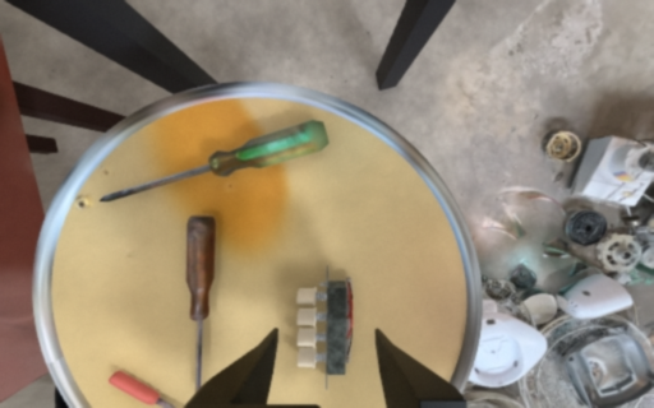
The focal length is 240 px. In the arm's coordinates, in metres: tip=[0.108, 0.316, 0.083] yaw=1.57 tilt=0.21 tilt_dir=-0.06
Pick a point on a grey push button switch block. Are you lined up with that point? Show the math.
Grey push button switch block: at (339, 305)
Spot straight below the gripper: (327, 335)
Offset right in the picture ≈ 0.009 m
Offset up in the picture ≈ 0.026 m
Picture right, in the arm's axes = (cos(yaw), sin(yaw)) = (cos(1.57), sin(1.57)) = (0.001, 1.000)
Picture up, in the arm's axes = (-sin(yaw), cos(yaw)) = (-1.000, 0.001)
Move = offset right * picture right + offset up * picture up = 0.009 * (0.001, 1.000) + 0.026 * (-1.000, 0.001) = (-0.026, 0.009) m
Target = tip + move = (0.108, 0.316) + (-0.026, 0.009) = (0.082, 0.325) m
Length of the move = sqrt((-0.026)^2 + 0.009^2) = 0.028 m
Lined up (within 0.02 m)? 0.028 >= 0.02, so no
